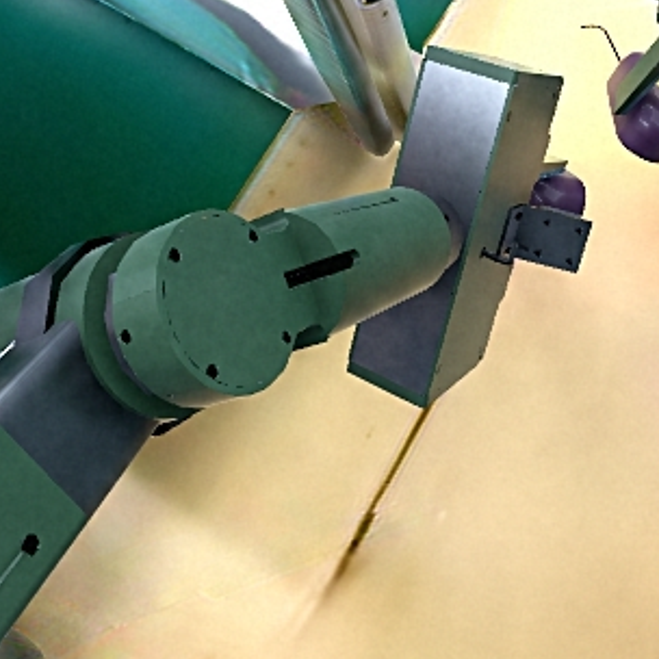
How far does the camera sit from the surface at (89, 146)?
Roughly 740 mm from the viewpoint.

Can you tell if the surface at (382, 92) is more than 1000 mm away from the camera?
no

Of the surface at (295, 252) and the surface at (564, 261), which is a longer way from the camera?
Probably the surface at (564, 261).

